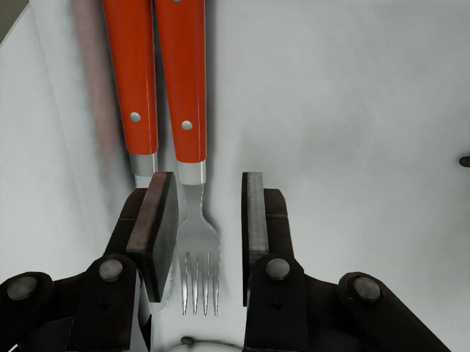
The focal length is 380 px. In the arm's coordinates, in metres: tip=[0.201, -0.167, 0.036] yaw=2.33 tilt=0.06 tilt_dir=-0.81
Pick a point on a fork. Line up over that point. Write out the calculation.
Fork: at (191, 82)
Spot straight below the gripper: (223, 126)
Gap right in the image: about -0.012 m
Gap up in the image: about 0.025 m
Image right, in the arm's axes = (cos(yaw), sin(yaw)) = (cos(2.33), sin(2.33)) = (-0.688, 0.725)
Image up, in the arm's axes = (-sin(yaw), cos(yaw)) = (-0.725, -0.688)
Move = gap right * image right + gap up * image up = -0.012 * (-0.688, 0.725) + 0.025 * (-0.725, -0.688) = (-0.010, -0.026) m
New position = tip + move = (0.201, -0.167) + (-0.010, -0.026) = (0.191, -0.193) m
Distance to move = sqrt((-0.010)^2 + (-0.026)^2) = 0.028 m
Already lined up (within 0.02 m)? 0.028 >= 0.02, so no
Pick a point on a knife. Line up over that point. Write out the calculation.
Knife: at (136, 16)
Spot straight below the gripper: (223, 126)
Gap right in the image: about -0.030 m
Gap up in the image: about 0.049 m
Image right, in the arm's axes = (cos(yaw), sin(yaw)) = (cos(2.33), sin(2.33)) = (-0.688, 0.725)
Image up, in the arm's axes = (-sin(yaw), cos(yaw)) = (-0.725, -0.688)
Move = gap right * image right + gap up * image up = -0.030 * (-0.688, 0.725) + 0.049 * (-0.725, -0.688) = (-0.015, -0.055) m
New position = tip + move = (0.201, -0.167) + (-0.015, -0.055) = (0.186, -0.222) m
Distance to move = sqrt((-0.015)^2 + (-0.055)^2) = 0.057 m
Already lined up (within 0.02 m)? 0.057 >= 0.02, so no
